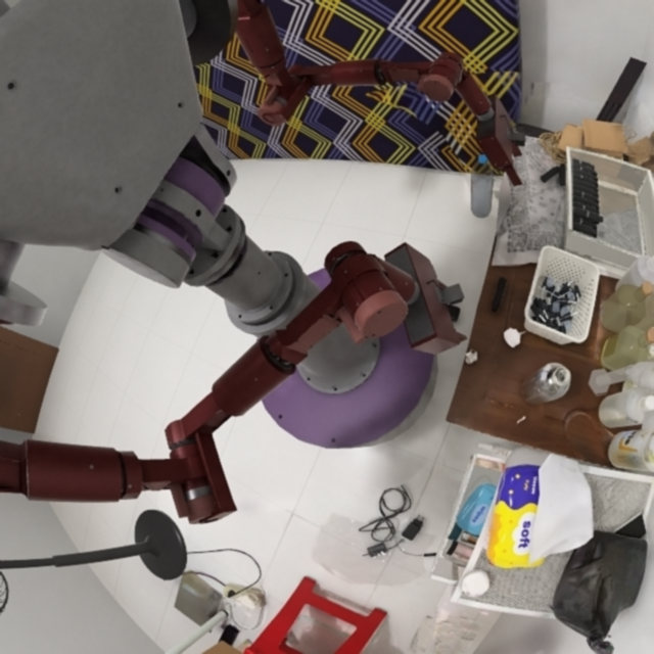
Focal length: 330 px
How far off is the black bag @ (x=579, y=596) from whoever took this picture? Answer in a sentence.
In this image, the depth of the black bag @ (x=579, y=596) is roughly 29.5 centimetres.

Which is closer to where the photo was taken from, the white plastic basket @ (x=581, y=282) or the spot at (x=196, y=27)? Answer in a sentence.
When the white plastic basket @ (x=581, y=282) and the spot at (x=196, y=27) are compared by distance to the camera, the closer is the spot at (x=196, y=27).

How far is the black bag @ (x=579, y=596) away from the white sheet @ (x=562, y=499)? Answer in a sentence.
The straight-line distance between the black bag @ (x=579, y=596) and the white sheet @ (x=562, y=499) is 19.9 centimetres.

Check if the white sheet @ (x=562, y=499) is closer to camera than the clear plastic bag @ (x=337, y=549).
Yes.

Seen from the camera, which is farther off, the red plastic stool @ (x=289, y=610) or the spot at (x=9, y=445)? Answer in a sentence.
Out of the red plastic stool @ (x=289, y=610) and the spot at (x=9, y=445), the one further from the camera is the red plastic stool @ (x=289, y=610).

